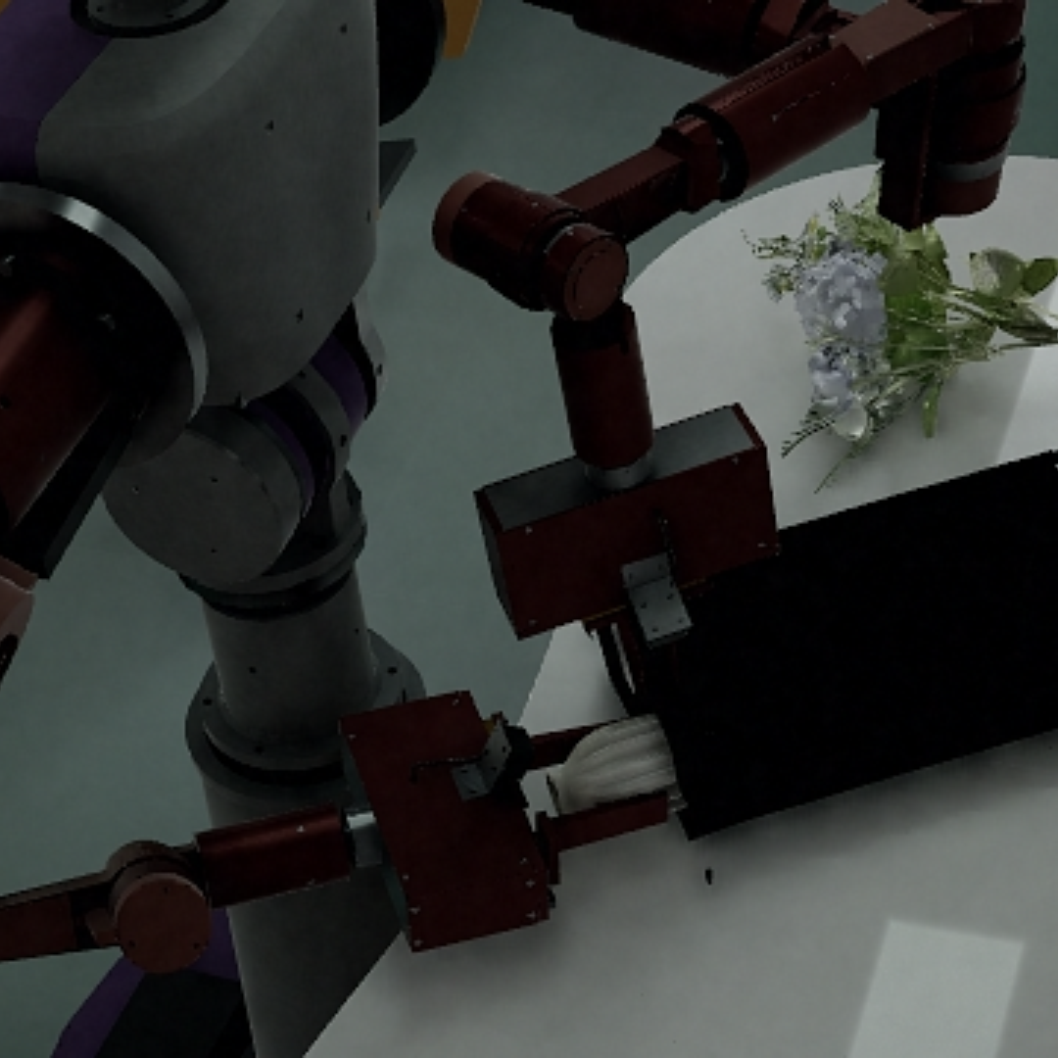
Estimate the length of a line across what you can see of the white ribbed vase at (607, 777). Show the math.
Physical span ≈ 7.5 cm
Edge pixels: (549, 795), (672, 758)
Span in the image = √((672 - 549)² + (795 - 758)²) = 128 px
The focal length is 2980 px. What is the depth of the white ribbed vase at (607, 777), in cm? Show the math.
Depth = focal length · physical span / span in the image = 2980 · 7.5 / 128 = 174.6 cm
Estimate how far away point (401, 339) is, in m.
3.462
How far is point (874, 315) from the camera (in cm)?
200.3
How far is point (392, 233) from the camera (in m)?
3.627
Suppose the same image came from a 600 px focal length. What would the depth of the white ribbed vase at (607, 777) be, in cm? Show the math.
Depth = focal length · physical span / span in the image = 600 · 7.5 / 128 = 35.2 cm
